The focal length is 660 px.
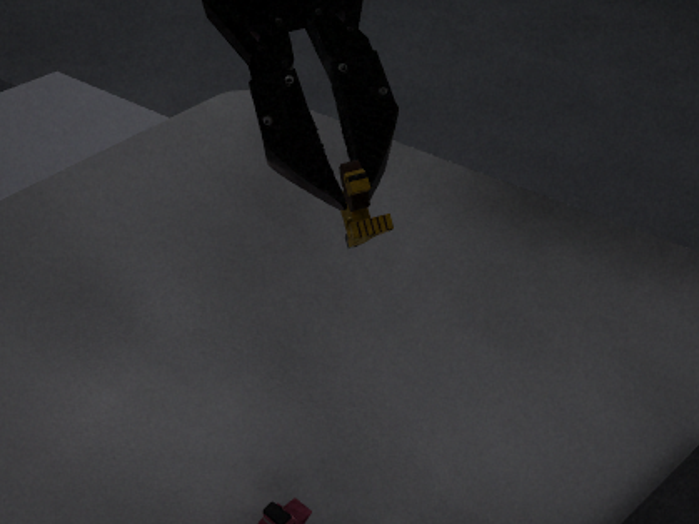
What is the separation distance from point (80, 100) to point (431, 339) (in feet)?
4.034

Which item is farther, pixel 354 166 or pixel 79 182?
pixel 79 182

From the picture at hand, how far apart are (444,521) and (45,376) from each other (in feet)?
0.827

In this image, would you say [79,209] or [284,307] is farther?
[79,209]

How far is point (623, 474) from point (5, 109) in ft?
4.593

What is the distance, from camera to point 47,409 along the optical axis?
0.386 meters

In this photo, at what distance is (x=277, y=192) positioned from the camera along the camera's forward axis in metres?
0.576

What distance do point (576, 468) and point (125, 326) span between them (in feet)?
0.965

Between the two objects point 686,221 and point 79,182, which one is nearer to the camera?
point 79,182

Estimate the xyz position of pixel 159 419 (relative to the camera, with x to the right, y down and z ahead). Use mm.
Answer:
(-111, 92, 385)

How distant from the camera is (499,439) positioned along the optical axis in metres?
0.389

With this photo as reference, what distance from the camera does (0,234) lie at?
0.510 metres

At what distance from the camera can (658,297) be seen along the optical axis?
495mm

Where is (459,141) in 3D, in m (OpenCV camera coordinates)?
(0.373, -0.411, 2.247)

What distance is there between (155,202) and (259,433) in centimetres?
25.3

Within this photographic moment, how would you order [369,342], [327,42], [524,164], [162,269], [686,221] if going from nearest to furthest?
[327,42] → [369,342] → [162,269] → [686,221] → [524,164]

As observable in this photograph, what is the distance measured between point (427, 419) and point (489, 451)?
3.9 cm

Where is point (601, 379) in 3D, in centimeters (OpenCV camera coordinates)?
(16.1, 7.5, 43.0)

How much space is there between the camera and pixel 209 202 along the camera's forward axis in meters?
0.558

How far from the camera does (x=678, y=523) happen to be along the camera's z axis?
0.338 m

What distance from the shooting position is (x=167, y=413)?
0.389 metres

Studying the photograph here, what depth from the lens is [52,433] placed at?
37.4 cm

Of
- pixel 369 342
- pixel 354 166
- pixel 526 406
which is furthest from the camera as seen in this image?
pixel 369 342
